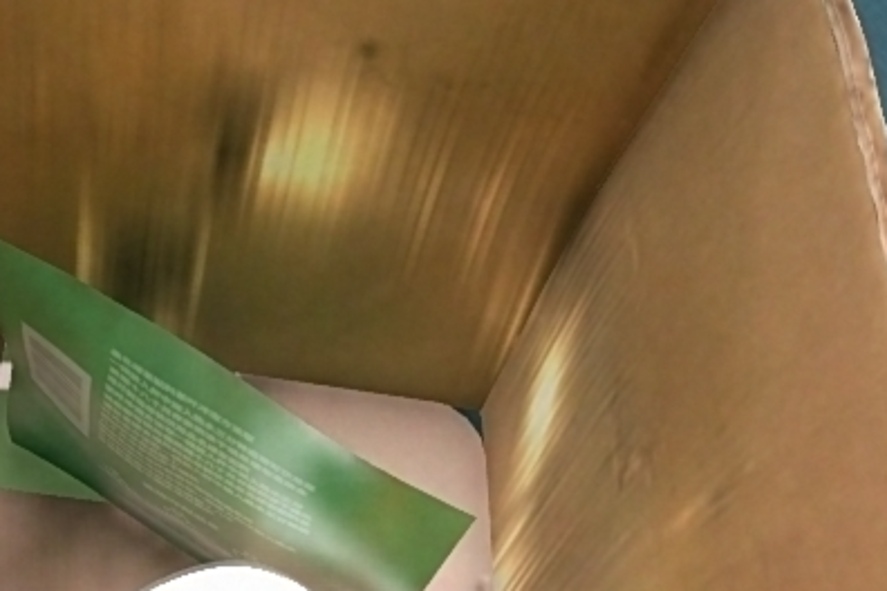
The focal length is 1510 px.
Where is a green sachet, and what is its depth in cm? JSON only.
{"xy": [243, 480], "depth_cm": 25.2}
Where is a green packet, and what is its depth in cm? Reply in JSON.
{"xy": [19, 468], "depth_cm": 32.0}
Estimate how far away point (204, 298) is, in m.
0.319
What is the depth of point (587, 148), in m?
0.272
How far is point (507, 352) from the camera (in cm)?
33.0
